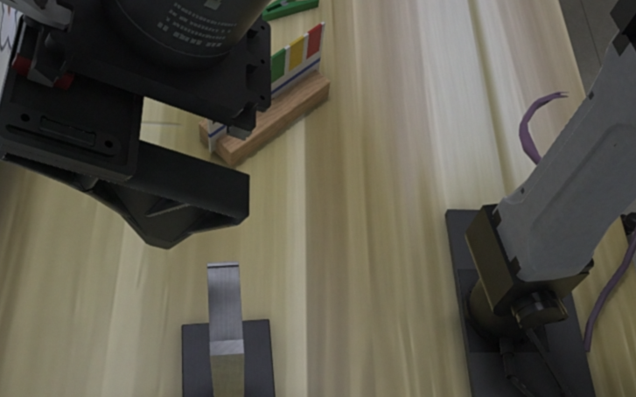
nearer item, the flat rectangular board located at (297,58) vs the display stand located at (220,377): display stand
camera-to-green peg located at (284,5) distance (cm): 86
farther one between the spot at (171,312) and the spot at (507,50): spot at (507,50)
